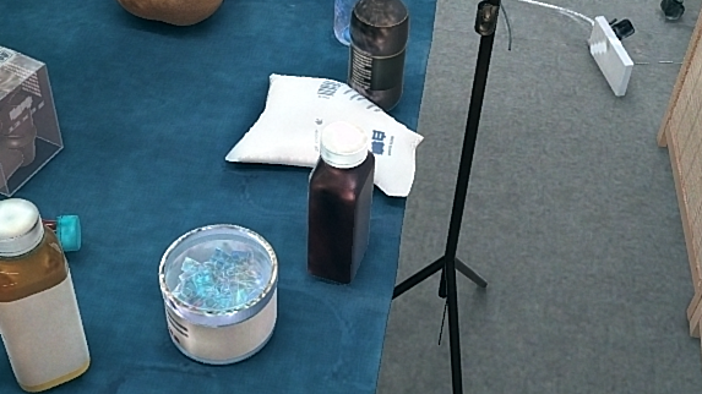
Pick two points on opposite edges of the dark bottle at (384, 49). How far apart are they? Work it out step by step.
Actual span ≈ 6.0 cm
Edges: (349, 46), (405, 51)
Apparent span = sqrt((405 - 349)^2 + (51 - 46)^2) = 56 px
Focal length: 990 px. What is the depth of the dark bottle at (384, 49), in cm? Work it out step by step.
Depth = focal length * actual span / apparent span = 990 * 6.0 / 56 = 106.1 cm
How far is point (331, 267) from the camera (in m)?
0.90
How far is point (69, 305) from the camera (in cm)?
76.1
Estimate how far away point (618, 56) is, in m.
2.29
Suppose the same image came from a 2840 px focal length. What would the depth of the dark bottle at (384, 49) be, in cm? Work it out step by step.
Depth = focal length * actual span / apparent span = 2840 * 6.0 / 56 = 304.3 cm
